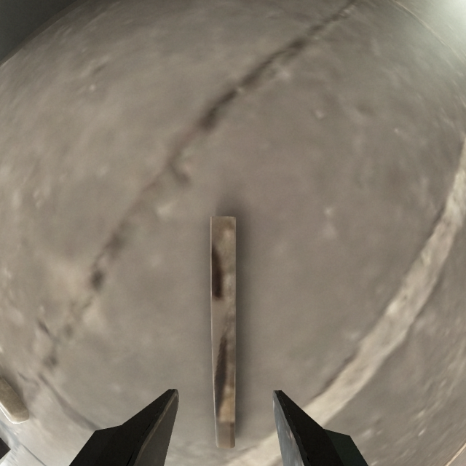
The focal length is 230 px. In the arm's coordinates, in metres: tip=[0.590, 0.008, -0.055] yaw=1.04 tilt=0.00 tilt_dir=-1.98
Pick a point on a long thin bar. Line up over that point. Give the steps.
Long thin bar: pixel (223, 309)
Going straight down, the gripper lands at: (227, 360)
Gap right in the image ≈ -0.002 m
Gap up in the image ≈ 0.025 m
Image right, in the arm's axes = (cos(yaw), sin(yaw)) = (cos(1.04), sin(1.04)) = (0.506, 0.862)
Image up, in the arm's axes = (-sin(yaw), cos(yaw)) = (-0.862, 0.506)
Move = gap right × image right + gap up × image up = -0.002 × (0.506, 0.862) + 0.025 × (-0.862, 0.506) = (-0.023, 0.011) m
New position = tip + move = (0.590, 0.008) + (-0.023, 0.011) = (0.567, 0.019) m
Distance to move = √((-0.023)² + 0.011²) = 0.025 m
Lined up already (within 0.02 m)? 0.025 ≥ 0.02, so no
